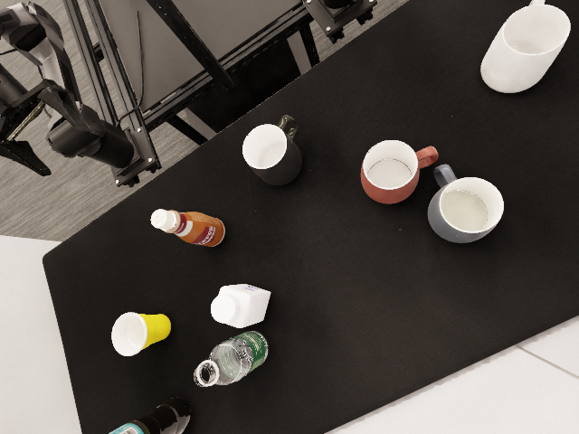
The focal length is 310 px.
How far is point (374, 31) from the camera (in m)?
0.606
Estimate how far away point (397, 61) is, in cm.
58.0
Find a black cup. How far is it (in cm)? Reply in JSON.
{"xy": [284, 155], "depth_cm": 51.6}
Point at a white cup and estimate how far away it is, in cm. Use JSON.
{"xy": [539, 34], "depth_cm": 48.3}
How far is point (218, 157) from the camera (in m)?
0.657
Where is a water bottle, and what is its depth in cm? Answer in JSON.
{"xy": [223, 358], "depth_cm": 42.2}
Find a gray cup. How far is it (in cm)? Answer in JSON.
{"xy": [461, 212], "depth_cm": 48.9}
